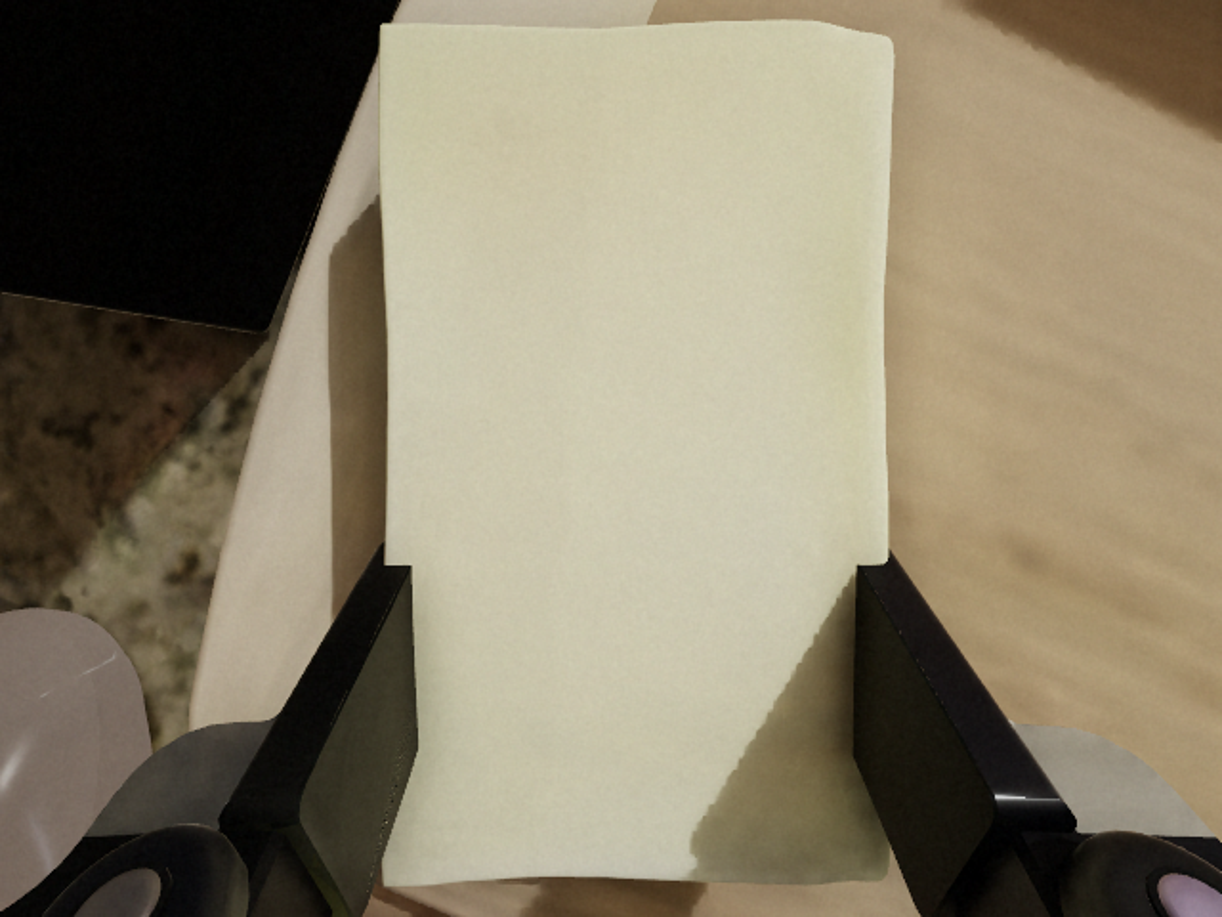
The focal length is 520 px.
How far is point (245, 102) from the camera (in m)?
0.10
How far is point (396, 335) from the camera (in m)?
0.07
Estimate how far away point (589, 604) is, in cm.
6.8
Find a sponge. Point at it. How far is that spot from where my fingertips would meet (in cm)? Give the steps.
Where the fingertips would meet: pixel (631, 568), depth ≈ 8.4 cm
Sponge: pixel (577, 190), depth ≈ 6.7 cm
Forward = object depth − fingertip depth = 6.7 − 8.4 = -1.7 cm
Right of the fingertips ≈ -0.8 cm
Down from the fingertips ≈ -5.3 cm
Total distance = √(forward² + right² + down²) = √((-1.7)² + (-0.8)² + (-5.3)²) = 5.6 cm
